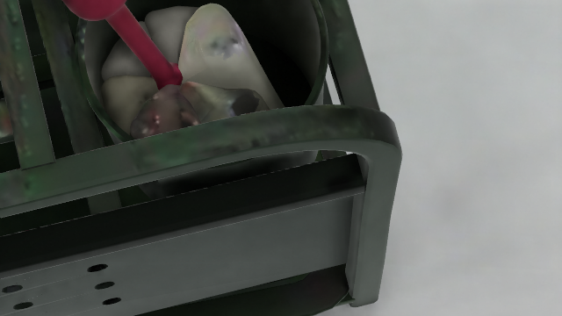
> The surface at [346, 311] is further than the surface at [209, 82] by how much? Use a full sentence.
The surface at [346, 311] sits deeper in the scene than the surface at [209, 82], by 0.157 m.
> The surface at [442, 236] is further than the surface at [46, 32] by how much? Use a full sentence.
The surface at [442, 236] sits deeper in the scene than the surface at [46, 32], by 0.180 m.
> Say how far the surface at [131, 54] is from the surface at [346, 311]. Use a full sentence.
The surface at [346, 311] lies at a distance from the surface at [131, 54] of about 0.191 m.
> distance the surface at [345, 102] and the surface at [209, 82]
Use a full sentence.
Between the surface at [345, 102] and the surface at [209, 82], the distance is 0.046 m.
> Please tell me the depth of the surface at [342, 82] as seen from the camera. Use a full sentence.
The z-distance from the camera to the surface at [342, 82] is 0.613 m.
